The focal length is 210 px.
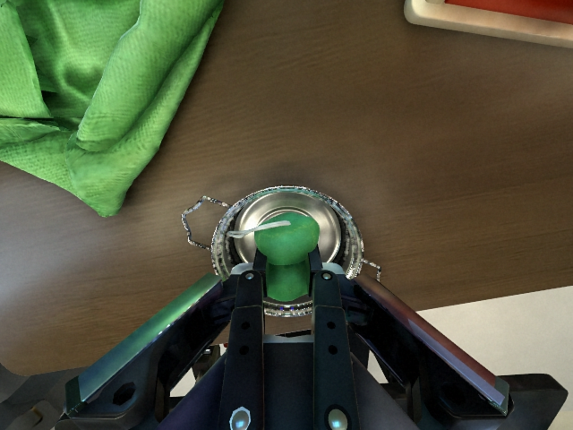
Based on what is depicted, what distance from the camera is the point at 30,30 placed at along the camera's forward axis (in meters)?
0.118

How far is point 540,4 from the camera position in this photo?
0.100m

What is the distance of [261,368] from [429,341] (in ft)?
0.196

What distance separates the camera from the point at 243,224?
0.537ft

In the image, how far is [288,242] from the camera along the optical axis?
121 mm

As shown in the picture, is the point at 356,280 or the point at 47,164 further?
the point at 47,164

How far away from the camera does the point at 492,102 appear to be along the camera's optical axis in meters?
0.134

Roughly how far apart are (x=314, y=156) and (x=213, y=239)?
0.087 m

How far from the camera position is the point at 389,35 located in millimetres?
121

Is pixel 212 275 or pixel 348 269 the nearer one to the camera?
pixel 212 275

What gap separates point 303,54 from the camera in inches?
4.91

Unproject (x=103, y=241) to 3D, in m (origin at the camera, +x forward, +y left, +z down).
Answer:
(0.171, 0.146, 0.021)

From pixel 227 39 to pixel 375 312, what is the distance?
17.0 cm

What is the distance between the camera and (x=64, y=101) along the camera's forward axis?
5.18 inches

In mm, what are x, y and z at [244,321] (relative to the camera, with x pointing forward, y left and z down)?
(80, 16, 40)

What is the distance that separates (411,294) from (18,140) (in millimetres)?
306

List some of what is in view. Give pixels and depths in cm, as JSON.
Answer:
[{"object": "green doll", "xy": [282, 244], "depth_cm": 12.1}]
